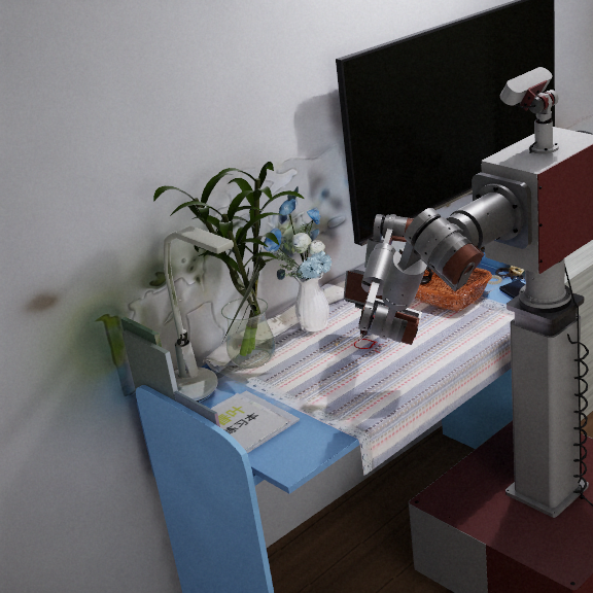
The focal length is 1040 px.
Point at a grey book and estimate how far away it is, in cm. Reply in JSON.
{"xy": [143, 360], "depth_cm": 262.5}
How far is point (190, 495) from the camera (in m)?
2.709
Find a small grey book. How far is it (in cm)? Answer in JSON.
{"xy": [196, 407], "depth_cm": 252.9}
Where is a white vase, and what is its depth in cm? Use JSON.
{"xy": [311, 321], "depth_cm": 296.7}
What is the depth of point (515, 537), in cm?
284.1
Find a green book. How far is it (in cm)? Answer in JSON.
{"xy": [142, 329], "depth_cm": 259.3}
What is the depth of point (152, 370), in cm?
261.0
